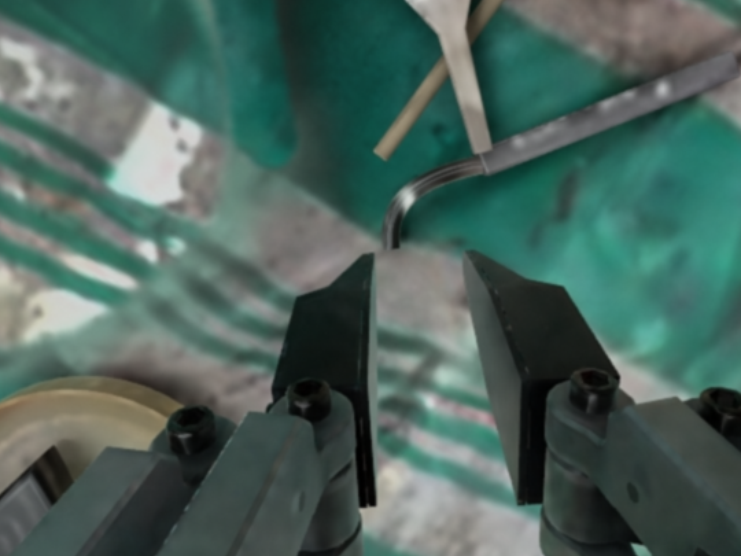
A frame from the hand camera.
1. What's the distance between the gripper's fingertips and the twig at column 421, row 95?
7.3cm
2. Hey, is pixel column 426, row 10 within 4cm of your fingertips right now? Write 1 for yes and 0 for no.
0
